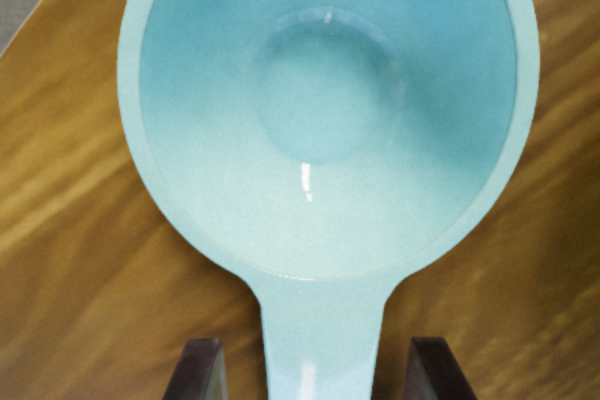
How far does the hand need to go straight ahead to be even with the light blue measuring cup at (258, 107)? Use inches. -> 1in
What's the lateral misalignment of the surface at (464, 42) relative to the jaws? Use inches. -> 1in right
Does the extended centerline of the gripper come within 0.9in of the light blue measuring cup at (258, 107)? -> nope
